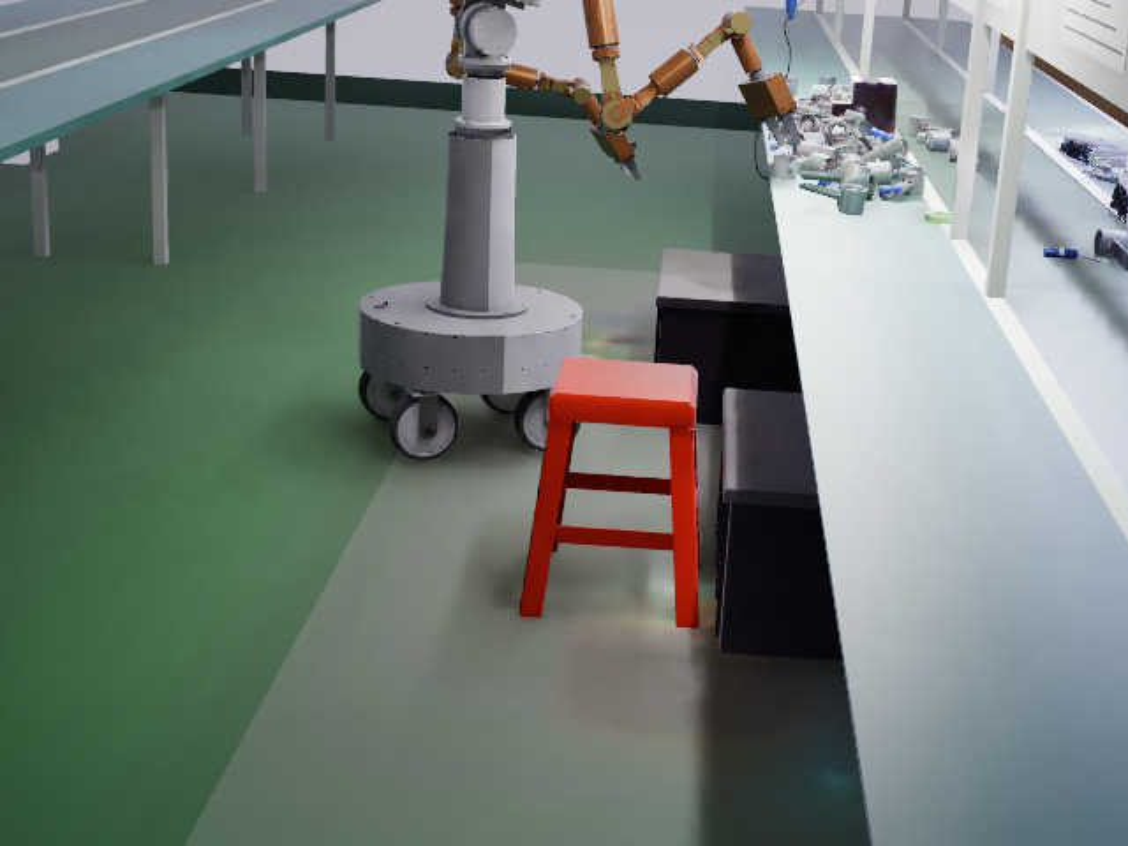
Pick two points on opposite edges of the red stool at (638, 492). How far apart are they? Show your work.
Physical size ≈ 30.1 cm
Endpoints: (539, 486), (697, 497)
Size in the image = √((697 - 539)² + (497 - 486)²) = 158 px
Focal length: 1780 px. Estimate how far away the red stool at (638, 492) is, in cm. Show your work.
Distance = focal length · physical size / size in the image = 1780 · 30.1 / 158 = 339.1 cm
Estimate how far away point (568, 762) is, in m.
2.897
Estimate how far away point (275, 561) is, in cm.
361.1
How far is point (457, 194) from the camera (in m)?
4.202
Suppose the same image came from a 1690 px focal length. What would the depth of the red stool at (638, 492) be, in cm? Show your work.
Distance = focal length · physical size / size in the image = 1690 · 30.1 / 158 = 322.0 cm
